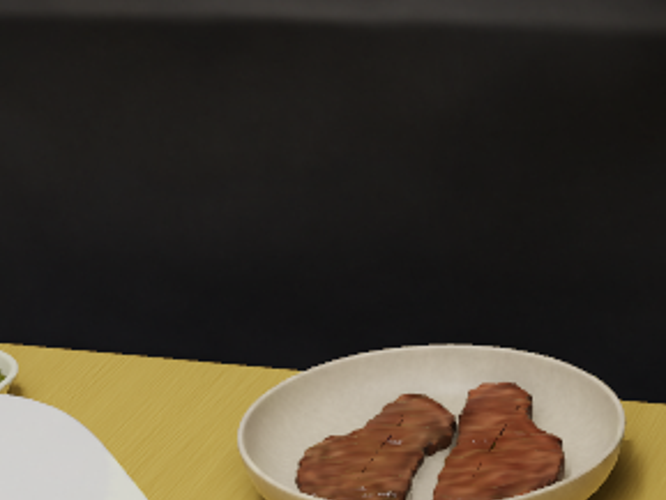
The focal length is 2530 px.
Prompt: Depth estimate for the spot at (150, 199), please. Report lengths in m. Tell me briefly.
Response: Looks like 1.66m.

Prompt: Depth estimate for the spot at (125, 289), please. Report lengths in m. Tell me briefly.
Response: Looks like 1.69m.

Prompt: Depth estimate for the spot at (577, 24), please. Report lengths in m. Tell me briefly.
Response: Looks like 1.50m.

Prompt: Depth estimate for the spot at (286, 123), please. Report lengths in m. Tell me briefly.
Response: Looks like 1.61m.

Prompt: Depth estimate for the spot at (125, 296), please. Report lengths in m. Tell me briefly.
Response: Looks like 1.69m.

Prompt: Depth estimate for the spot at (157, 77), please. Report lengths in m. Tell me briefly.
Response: Looks like 1.63m.

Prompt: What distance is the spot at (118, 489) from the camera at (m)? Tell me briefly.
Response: 0.96m or so.

